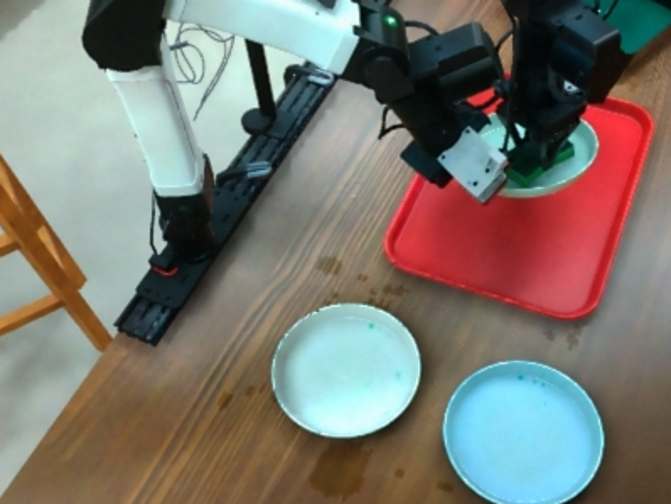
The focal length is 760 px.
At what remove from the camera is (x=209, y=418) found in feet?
3.068

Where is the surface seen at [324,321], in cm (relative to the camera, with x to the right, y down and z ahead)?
(-1.4, 9.1, 99.2)

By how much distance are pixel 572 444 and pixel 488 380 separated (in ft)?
0.412

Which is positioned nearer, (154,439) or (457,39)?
(457,39)

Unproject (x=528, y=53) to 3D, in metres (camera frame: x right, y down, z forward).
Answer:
(0.216, -0.222, 0.854)

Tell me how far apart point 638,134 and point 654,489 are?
55.0 centimetres

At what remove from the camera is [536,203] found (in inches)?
42.33

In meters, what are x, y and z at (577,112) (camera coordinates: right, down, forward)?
(0.286, -0.165, 0.893)

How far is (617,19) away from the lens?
126.9cm

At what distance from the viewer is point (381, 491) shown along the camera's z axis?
859mm

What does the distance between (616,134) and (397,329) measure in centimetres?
47.4

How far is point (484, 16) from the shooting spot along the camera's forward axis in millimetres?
1322

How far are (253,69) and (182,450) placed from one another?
0.532 metres

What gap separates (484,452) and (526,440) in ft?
0.172

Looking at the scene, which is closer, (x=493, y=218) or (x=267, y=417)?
(x=267, y=417)

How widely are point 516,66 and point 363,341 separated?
0.382 metres

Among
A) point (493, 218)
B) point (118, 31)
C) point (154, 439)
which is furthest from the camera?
point (493, 218)

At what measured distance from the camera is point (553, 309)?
3.189 feet

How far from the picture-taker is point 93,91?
2420 millimetres

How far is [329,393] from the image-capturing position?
0.934 m

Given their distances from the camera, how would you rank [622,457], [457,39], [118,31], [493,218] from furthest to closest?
[493,218] > [622,457] > [457,39] > [118,31]

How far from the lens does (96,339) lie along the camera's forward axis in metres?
1.806

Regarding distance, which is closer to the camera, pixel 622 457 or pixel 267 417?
pixel 622 457
